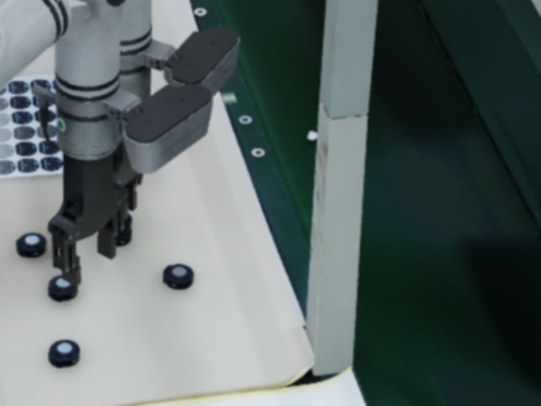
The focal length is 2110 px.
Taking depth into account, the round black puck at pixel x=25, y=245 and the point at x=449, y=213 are 0.45 m apart.
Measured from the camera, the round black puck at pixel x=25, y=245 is 2.12 m away.
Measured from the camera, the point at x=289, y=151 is 2.30 m away.
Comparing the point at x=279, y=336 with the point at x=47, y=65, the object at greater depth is the point at x=47, y=65.
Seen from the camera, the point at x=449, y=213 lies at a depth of 2.22 m.
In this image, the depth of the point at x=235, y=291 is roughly 2.10 m.
